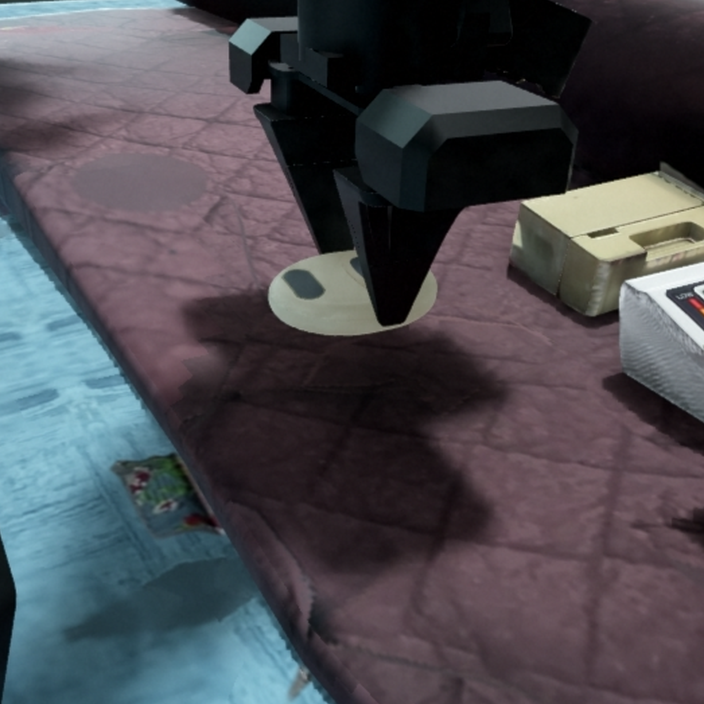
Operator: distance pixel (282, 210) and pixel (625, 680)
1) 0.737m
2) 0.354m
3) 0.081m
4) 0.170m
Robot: 2) 0.354m
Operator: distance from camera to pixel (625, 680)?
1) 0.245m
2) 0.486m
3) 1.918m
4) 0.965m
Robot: 1) 0.245m
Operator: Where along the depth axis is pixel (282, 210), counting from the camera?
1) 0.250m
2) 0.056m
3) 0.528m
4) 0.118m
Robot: 3) 0.528m
